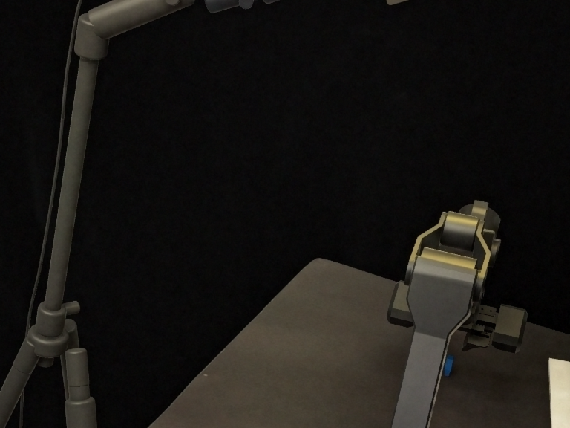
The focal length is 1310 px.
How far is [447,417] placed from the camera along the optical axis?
180.0 cm

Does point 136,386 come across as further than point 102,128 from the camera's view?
Yes

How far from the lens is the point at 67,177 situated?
5.131ft

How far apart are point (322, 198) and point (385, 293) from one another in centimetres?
48.7

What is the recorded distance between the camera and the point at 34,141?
2.778 m

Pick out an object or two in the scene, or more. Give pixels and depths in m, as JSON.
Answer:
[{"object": "light stand", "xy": [119, 15], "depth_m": 1.463}]

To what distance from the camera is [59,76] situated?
2.693 m

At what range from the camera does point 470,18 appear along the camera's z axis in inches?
90.51

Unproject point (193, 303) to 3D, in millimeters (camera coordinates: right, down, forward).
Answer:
(-193, 188, 2766)

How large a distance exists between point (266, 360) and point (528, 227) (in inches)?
28.50

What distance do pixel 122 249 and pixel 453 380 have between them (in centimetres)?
108.2

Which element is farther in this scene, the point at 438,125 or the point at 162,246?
the point at 162,246

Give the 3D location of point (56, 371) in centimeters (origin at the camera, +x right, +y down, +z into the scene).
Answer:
(-52.0, 35.8, 298.4)

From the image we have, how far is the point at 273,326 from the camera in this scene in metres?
1.961

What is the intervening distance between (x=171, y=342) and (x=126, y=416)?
0.784ft

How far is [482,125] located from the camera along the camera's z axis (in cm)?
236.2

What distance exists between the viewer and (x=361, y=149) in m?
2.475

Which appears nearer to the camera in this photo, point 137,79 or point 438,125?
point 438,125
